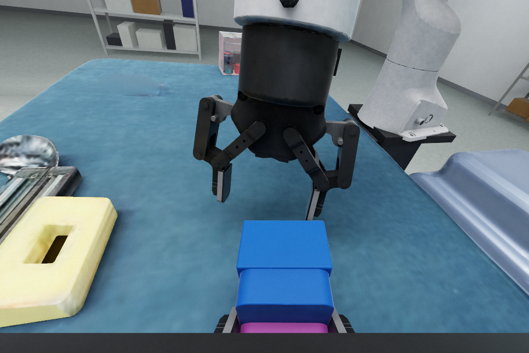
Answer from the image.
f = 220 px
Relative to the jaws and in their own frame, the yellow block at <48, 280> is 194 mm to the left, 22 mm up and 17 mm forward.
